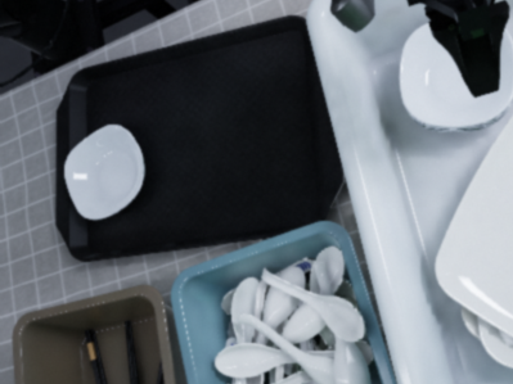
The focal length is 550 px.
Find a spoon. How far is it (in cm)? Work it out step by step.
Location: (350, 367)
Edge pixels: (334, 373), (368, 368)
Apparent size = √((368 - 334)² + (373 - 368)²) = 34 px
True size ≈ 3.7 cm
Distance from the camera = focal length · true size / apparent size = 550 · 3.7 / 34 = 59.9 cm
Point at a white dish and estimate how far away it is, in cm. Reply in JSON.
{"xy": [112, 159], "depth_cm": 79.5}
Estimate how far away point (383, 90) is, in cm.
68.3
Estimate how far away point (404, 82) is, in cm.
62.3
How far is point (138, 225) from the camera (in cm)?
76.9
